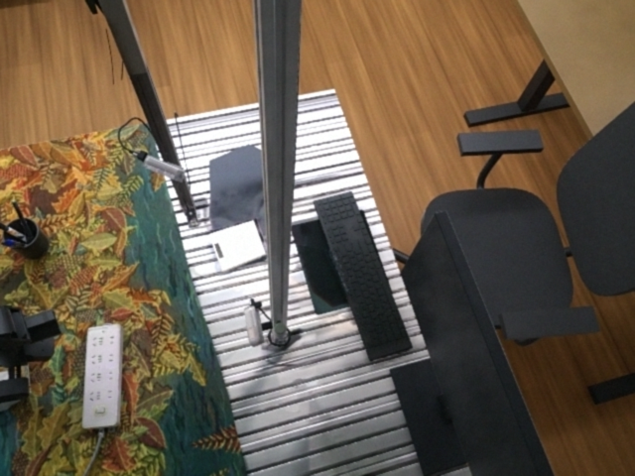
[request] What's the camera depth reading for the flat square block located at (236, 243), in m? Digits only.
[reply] 1.43
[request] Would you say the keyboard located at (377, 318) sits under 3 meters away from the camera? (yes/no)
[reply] Yes
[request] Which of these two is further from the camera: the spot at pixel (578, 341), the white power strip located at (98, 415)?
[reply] spot at pixel (578, 341)
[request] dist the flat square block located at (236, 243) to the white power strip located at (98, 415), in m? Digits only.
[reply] 0.52
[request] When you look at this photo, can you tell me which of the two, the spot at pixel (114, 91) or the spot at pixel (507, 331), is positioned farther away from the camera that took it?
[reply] spot at pixel (114, 91)
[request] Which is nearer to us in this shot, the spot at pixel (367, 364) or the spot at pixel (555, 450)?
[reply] spot at pixel (367, 364)
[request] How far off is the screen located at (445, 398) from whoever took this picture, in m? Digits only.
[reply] 1.19
